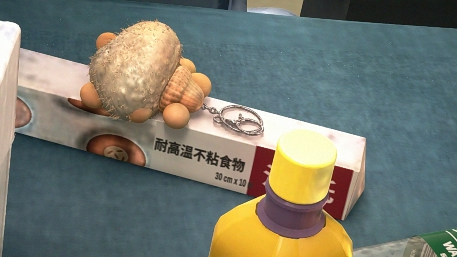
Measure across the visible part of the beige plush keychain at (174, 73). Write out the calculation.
True span ≈ 6.0 cm
Edges: (170, 127), (178, 39)
Span in the image = √((178 − 170)² + (127 − 39)²) = 88 px
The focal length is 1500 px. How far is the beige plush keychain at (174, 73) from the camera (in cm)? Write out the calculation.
Distance from the camera = focal length × true span ÷ span in the image = 1500 × 6.0 ÷ 88 = 102.3 cm
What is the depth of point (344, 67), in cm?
115.5
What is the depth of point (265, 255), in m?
0.73
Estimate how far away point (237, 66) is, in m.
1.13
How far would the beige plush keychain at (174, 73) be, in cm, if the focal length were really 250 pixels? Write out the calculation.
Distance from the camera = focal length × true span ÷ span in the image = 250 × 6.0 ÷ 88 = 17.0 cm
